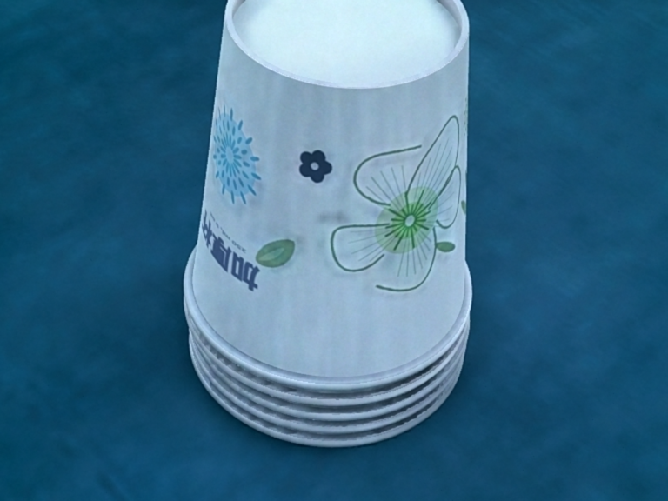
**Range to the stacked white paper cups @ (369, 116)? Use centimetres.**
26.4

**Can you tell if point (86, 215) is more than 70 cm away from the camera?**
nope

**What's the distance to point (583, 265) from the camera position? Use centimetres.**
37.6

**Is point (346, 317) farther from the camera than point (70, 77), or is it the other way around?**
point (70, 77)

**distance camera point (555, 424)
Use centimetres.**
33.2

**How much depth separates point (257, 473) from point (54, 74)? Use centimetres.**
11.5

